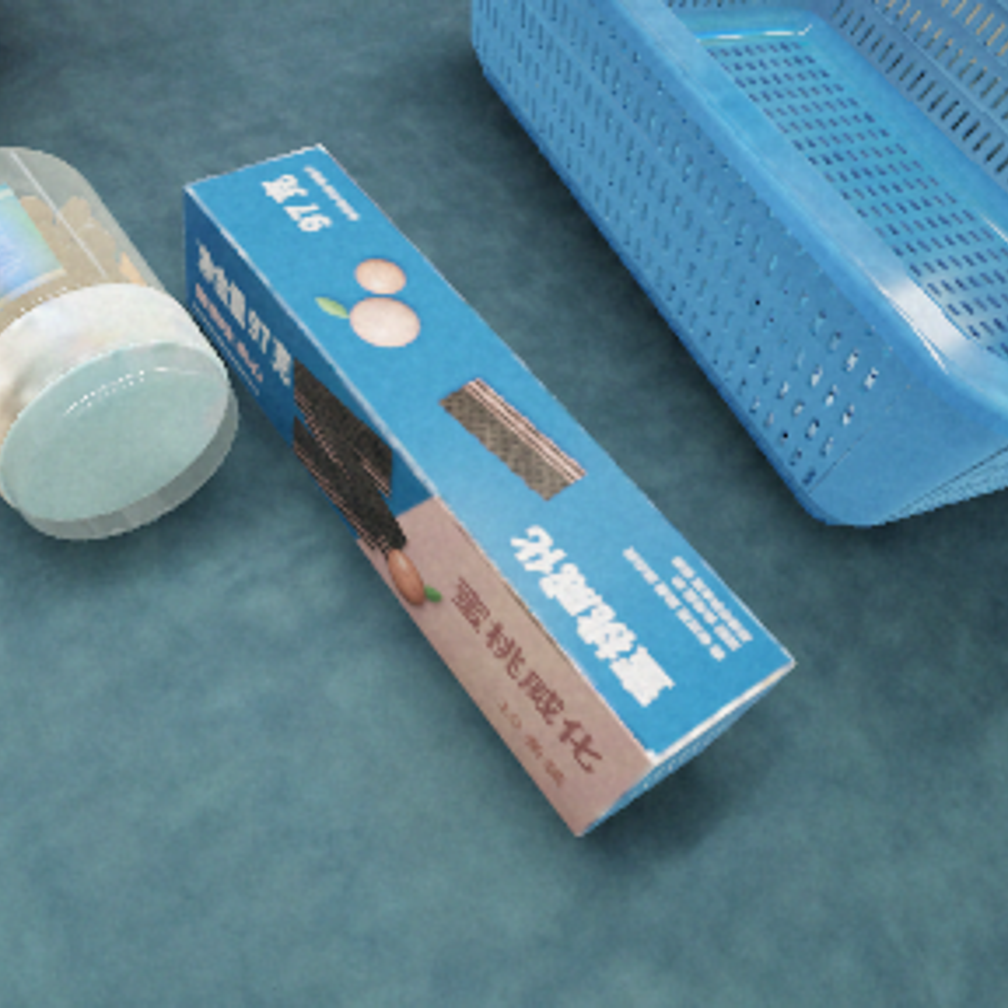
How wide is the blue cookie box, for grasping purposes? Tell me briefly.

Maybe 0.071 metres.

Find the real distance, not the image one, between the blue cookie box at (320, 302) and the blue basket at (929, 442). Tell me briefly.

approx 0.169 metres

